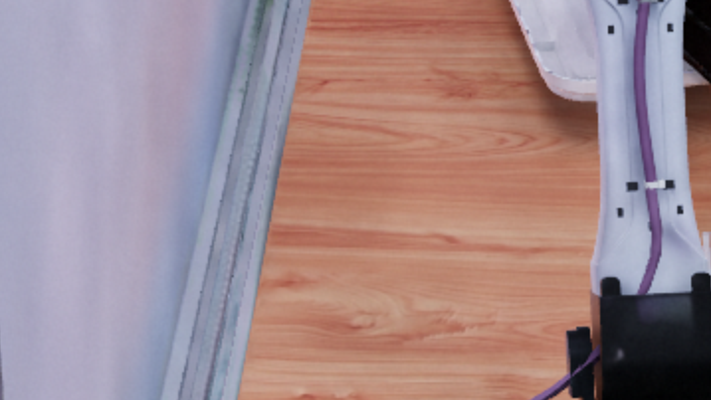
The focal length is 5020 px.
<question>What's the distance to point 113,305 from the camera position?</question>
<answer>291 cm</answer>
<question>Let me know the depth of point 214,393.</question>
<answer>304 cm</answer>
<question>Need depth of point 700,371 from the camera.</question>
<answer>279 cm</answer>
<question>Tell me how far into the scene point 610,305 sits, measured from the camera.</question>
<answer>279 cm</answer>
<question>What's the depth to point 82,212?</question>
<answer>277 cm</answer>
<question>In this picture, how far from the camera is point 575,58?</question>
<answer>321 cm</answer>
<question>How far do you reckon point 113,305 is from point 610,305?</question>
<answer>31 cm</answer>
